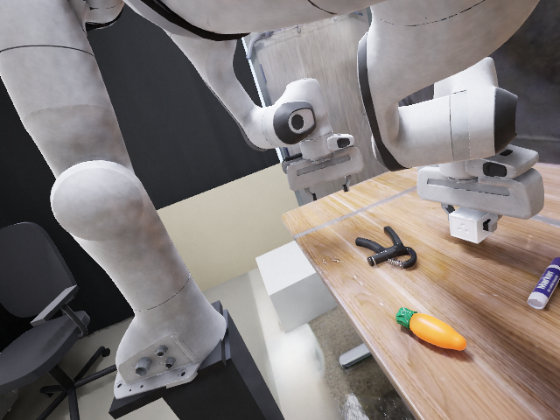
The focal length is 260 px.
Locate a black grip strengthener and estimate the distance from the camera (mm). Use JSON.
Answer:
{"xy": [394, 251], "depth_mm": 572}

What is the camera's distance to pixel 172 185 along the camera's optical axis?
77.71 inches

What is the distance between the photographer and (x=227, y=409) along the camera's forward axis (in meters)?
0.519

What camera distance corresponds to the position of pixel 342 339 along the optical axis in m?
1.419

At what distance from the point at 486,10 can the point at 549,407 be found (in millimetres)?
404

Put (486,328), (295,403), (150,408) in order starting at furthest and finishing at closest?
(150,408) > (295,403) > (486,328)

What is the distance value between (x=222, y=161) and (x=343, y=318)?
1389mm

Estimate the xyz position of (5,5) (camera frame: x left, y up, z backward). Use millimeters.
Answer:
(311, 232, -291)

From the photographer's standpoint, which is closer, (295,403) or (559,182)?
(559,182)

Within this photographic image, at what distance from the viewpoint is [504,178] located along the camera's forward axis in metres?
0.399

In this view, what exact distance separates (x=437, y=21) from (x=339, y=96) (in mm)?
2160

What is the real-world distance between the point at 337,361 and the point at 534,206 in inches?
47.94

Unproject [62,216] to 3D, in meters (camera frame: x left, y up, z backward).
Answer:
(0.252, -0.008, -0.297)

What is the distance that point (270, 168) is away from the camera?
2.085 metres

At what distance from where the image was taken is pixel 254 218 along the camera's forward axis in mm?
2182

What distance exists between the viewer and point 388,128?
33.4cm

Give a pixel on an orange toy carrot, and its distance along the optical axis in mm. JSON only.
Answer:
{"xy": [437, 337], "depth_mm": 363}

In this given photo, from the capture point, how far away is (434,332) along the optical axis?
0.367 m

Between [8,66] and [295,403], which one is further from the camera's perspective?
[295,403]
